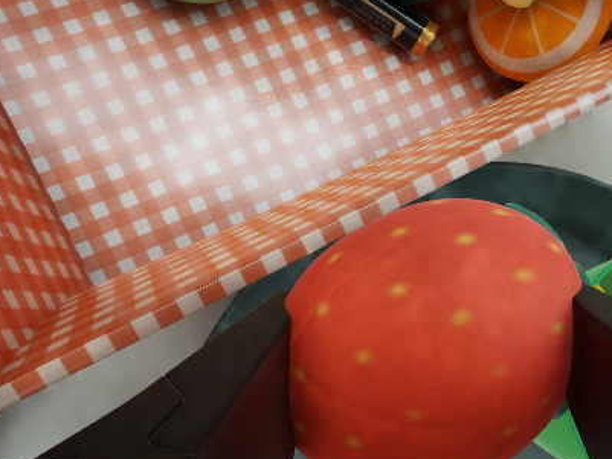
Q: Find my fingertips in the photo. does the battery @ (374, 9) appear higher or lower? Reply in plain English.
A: The battery @ (374, 9) is higher in the photo.
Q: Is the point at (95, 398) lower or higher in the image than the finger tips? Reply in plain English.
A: In the image, the point at (95, 398) appears lower than the finger tips.
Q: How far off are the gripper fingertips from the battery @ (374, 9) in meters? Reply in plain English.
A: 0.178 metres in a straight line.
